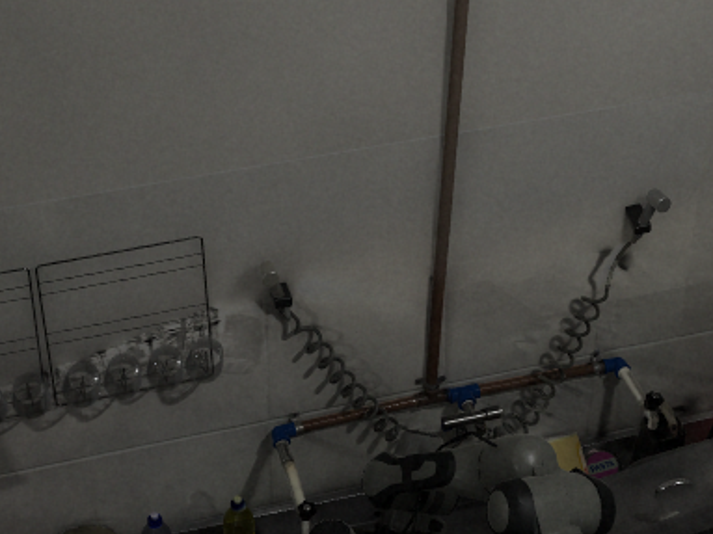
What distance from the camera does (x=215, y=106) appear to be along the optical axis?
333.5 cm

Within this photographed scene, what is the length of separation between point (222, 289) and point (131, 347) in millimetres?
193

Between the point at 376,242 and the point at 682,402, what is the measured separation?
2.847 feet

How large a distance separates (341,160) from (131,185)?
36.0 centimetres

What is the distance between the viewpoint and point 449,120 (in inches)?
135.91

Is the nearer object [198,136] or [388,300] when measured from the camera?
[198,136]

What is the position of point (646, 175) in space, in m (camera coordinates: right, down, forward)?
(0.530, -0.167, 3.694)

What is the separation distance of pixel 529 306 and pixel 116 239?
82.8cm

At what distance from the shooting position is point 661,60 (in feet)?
11.580

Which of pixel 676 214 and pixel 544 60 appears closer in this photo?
pixel 544 60

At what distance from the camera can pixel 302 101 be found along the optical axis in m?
3.375

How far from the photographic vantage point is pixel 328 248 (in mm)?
3595

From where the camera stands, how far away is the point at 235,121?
3.365 metres

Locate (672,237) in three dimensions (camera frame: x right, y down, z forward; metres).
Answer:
(0.597, -0.057, 3.812)

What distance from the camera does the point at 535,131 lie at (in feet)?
11.658

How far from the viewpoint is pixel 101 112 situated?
3281mm

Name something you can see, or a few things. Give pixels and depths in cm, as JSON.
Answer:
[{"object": "grey rectangular slab", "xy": [682, 482], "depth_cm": 378.0}]
